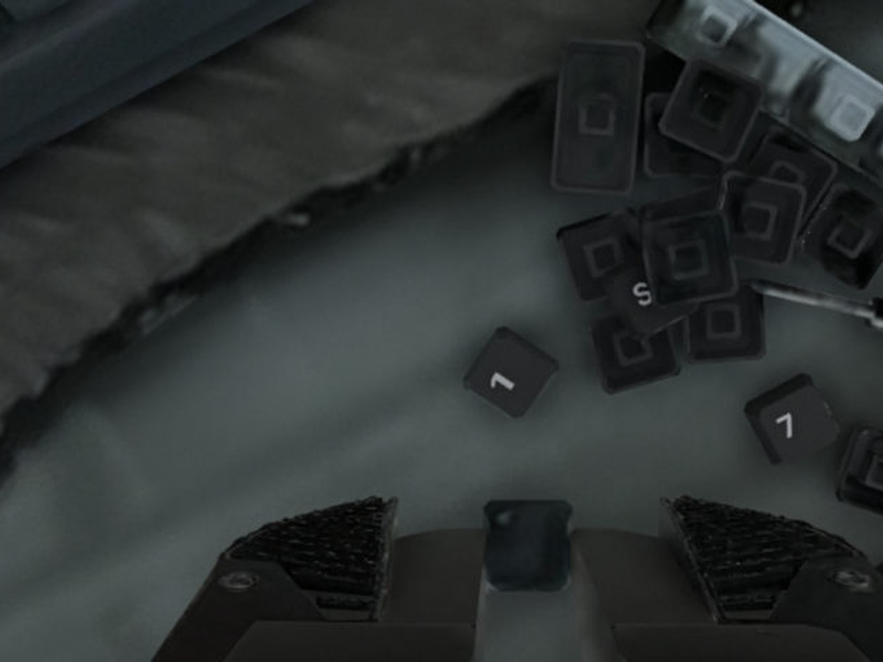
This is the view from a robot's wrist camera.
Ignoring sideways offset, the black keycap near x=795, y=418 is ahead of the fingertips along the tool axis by 2 cm.
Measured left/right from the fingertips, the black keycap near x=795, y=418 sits 6 cm to the right.
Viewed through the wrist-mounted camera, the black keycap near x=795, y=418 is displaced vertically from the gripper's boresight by 2 cm up.
